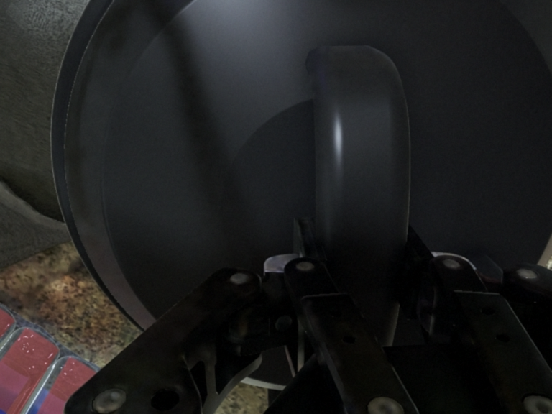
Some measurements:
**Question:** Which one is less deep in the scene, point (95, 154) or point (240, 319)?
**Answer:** point (240, 319)

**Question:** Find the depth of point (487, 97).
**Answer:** 0.179 m

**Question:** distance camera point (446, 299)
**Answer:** 0.108 m

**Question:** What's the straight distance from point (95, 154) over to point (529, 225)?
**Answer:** 0.193 m

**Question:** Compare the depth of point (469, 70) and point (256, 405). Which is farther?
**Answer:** point (256, 405)

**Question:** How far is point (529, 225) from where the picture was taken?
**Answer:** 0.202 m

